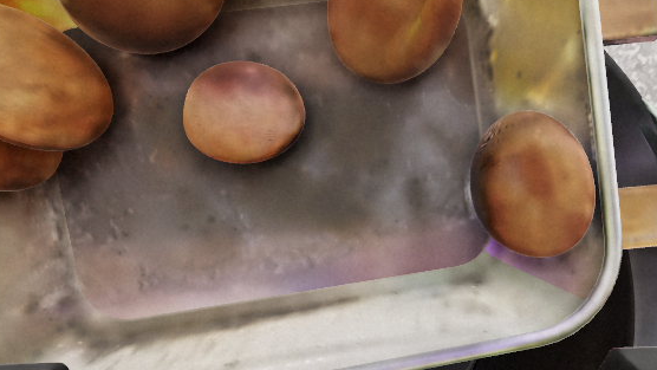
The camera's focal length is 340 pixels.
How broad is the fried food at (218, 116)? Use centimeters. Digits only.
7.1

